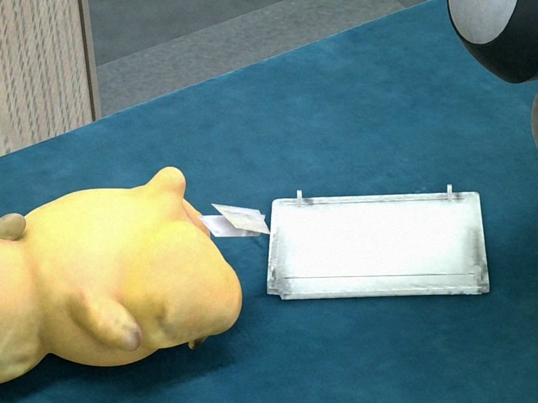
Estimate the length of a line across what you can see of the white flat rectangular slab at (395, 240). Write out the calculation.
Real span ≈ 14.3 cm
Edge pixels: (269, 244), (483, 238)
Span in pixels = sqrt((483 - 269)^2 + (244 - 238)^2) = 214 px
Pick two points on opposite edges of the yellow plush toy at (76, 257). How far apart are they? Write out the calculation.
Real span ≈ 10.8 cm
Edge pixels: (61, 197), (103, 366)
Span in pixels = sqrt((103 - 61)^2 + (366 - 197)^2) = 174 px
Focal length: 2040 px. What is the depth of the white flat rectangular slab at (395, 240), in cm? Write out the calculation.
Depth = focal length * real span / span in pixels = 2040 * 14.3 / 214 = 136.3 cm
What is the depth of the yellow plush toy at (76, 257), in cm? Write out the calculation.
Depth = focal length * real span / span in pixels = 2040 * 10.8 / 174 = 126.6 cm
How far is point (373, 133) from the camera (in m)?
1.46
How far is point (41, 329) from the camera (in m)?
1.24
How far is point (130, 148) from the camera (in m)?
1.47
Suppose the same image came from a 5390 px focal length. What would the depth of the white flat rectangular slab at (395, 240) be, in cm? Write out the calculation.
Depth = focal length * real span / span in pixels = 5390 * 14.3 / 214 = 360.2 cm
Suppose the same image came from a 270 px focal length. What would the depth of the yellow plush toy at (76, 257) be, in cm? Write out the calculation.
Depth = focal length * real span / span in pixels = 270 * 10.8 / 174 = 16.8 cm
